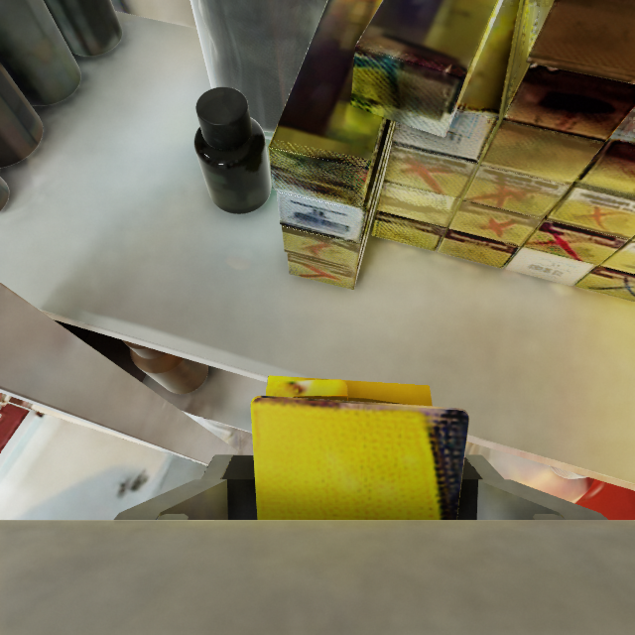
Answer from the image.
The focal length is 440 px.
Say how far the tool tip is from the yellowish box at (451, 182). (Unit: inches)
around 7.4 inches
